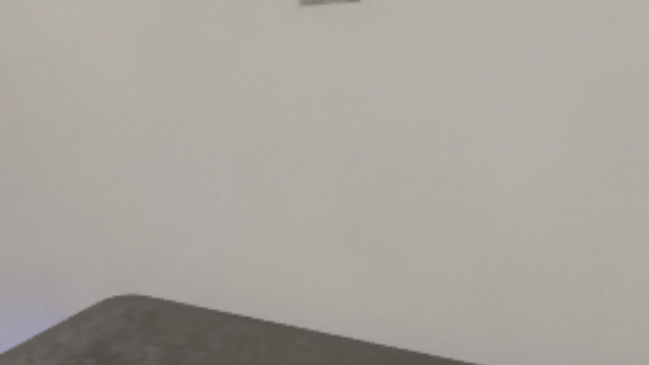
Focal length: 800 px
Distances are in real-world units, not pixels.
<question>Measure how far the spot at <266, 100> and the spot at <296, 308> are from each other.</question>
<answer>~296 mm</answer>
<question>In terms of distance from the camera, does the spot at <266, 100> exceed the spot at <95, 162>? True or false?</question>
<answer>False</answer>
<question>Compared with the spot at <102, 8>, is the spot at <470, 149> closer to the camera? True or false?</question>
<answer>True</answer>
<question>Measure the spot at <95, 162> to the spot at <255, 195>, straight line.</question>
<answer>~297 mm</answer>
<question>Judging from the image, how far is the spot at <102, 8> from the spot at <470, 149>?</question>
<answer>~576 mm</answer>
<question>How far away does the spot at <396, 352> sit from the point where this was shot?</question>
<answer>~1066 mm</answer>
<question>In this photo, does the spot at <255, 195> lie less than 500 mm from the point the shot was taken from? True or false?</question>
<answer>False</answer>
<question>Checking: how far is the spot at <296, 308> from my camera right now?</question>
<answer>~1139 mm</answer>
